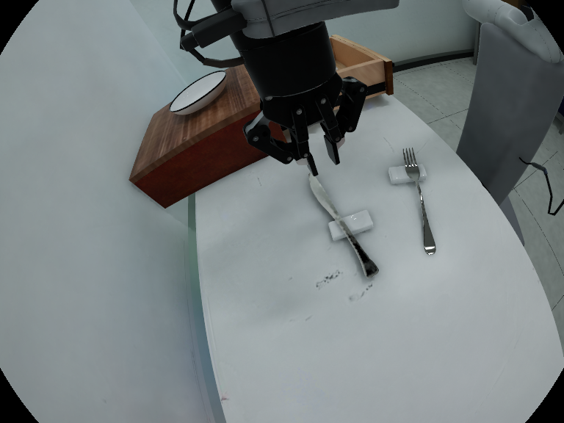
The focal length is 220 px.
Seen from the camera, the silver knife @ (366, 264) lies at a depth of 0.302 m.
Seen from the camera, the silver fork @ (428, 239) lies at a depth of 0.297 m.
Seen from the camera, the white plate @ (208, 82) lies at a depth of 0.544 m.
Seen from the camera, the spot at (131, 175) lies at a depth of 0.453 m.
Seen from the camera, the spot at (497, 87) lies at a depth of 0.261 m.
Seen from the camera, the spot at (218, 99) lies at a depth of 0.476 m.
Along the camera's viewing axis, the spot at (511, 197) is 0.653 m out.
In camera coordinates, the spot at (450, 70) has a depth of 1.202 m.
